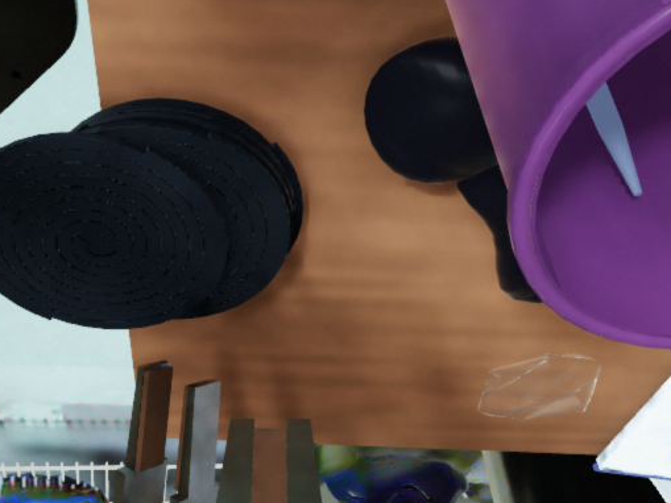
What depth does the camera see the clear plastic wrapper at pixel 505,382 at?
Approximately 445 mm.
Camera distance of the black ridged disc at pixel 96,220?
Approximately 329 mm.
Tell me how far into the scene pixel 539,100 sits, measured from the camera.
Approximately 136 mm.
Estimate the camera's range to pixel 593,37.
Approximately 127 mm.
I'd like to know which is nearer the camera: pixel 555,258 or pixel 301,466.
Pixel 301,466.
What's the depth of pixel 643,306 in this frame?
Approximately 172 mm.
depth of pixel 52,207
Approximately 322 mm.
